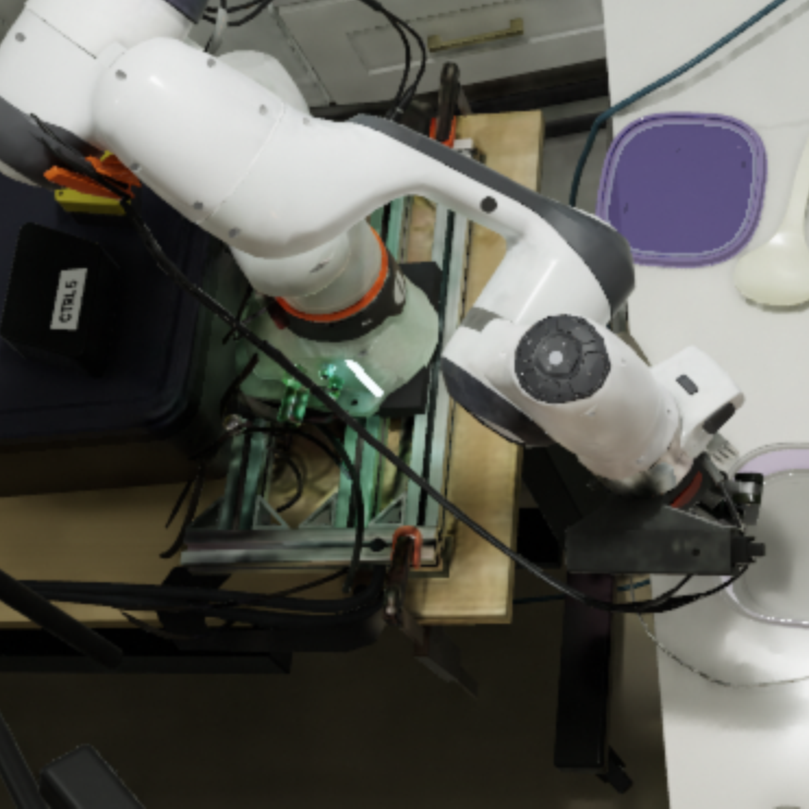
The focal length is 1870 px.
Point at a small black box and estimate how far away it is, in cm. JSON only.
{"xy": [59, 330], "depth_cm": 184.4}
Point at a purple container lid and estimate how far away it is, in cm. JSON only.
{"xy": [646, 190], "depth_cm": 183.6}
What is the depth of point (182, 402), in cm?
184.3
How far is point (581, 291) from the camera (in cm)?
142.2
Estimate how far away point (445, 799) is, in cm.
256.5
